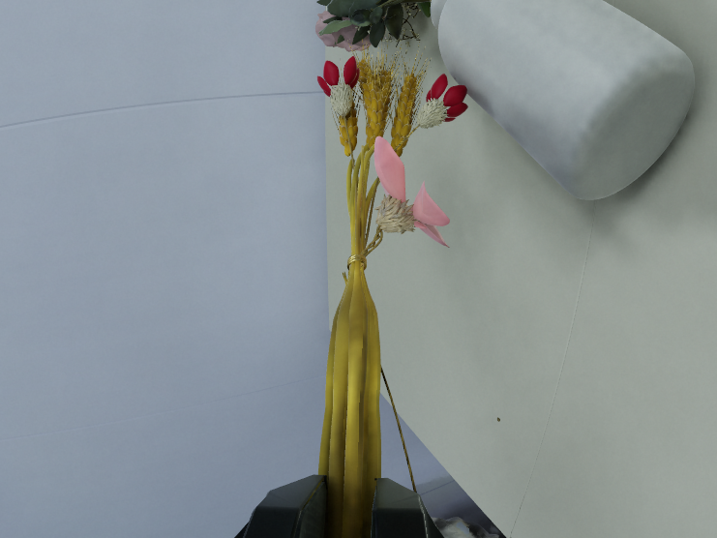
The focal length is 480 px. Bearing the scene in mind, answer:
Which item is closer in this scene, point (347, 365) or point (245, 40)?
point (347, 365)

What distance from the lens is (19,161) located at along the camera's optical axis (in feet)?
1.432

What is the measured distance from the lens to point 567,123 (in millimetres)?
157

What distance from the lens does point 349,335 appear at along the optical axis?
0.122 m

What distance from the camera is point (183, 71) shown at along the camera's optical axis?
48.3 cm

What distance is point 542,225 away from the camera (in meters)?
0.281

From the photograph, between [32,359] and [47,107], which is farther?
[32,359]

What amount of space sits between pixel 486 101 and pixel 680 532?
25.8 cm

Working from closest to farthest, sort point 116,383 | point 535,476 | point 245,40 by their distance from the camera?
point 535,476, point 245,40, point 116,383

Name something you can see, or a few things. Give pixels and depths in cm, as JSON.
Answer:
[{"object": "white vase", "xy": [589, 126], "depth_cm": 15.2}, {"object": "yellow flower bouquet", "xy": [348, 508], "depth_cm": 8.8}]

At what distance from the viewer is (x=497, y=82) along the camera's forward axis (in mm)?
186

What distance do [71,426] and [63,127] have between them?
40.5 cm

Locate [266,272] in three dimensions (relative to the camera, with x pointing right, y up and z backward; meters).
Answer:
(-0.120, -0.005, -0.623)

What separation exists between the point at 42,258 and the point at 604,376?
0.571 m

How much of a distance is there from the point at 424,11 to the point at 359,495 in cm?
30.4

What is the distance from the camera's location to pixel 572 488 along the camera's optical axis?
0.934ft

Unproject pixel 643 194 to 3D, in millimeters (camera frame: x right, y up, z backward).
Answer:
(142, 36, -209)

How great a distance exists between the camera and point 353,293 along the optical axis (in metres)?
0.134
